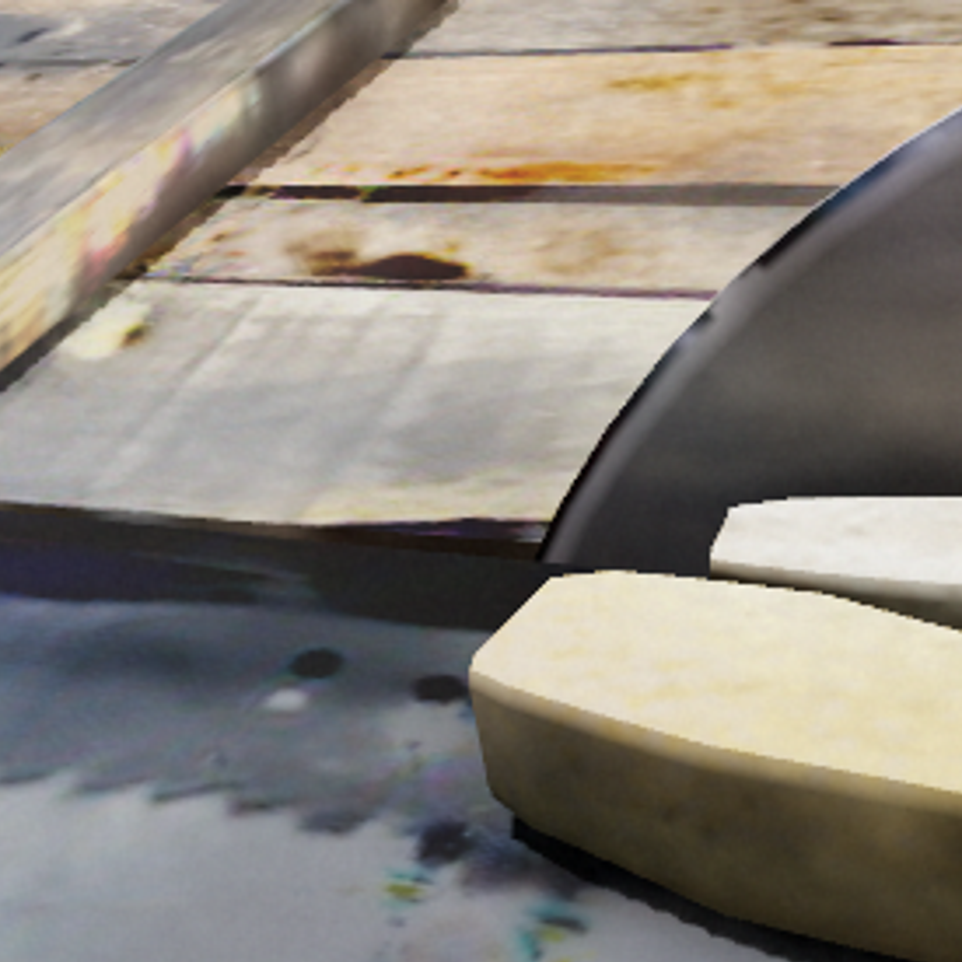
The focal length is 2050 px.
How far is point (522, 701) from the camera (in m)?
0.25
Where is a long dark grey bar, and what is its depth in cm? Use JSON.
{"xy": [57, 208], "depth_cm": 42.8}
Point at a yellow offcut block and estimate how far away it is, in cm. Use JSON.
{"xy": [851, 823], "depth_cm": 23.1}
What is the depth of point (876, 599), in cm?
27.3
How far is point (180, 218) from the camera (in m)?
0.47
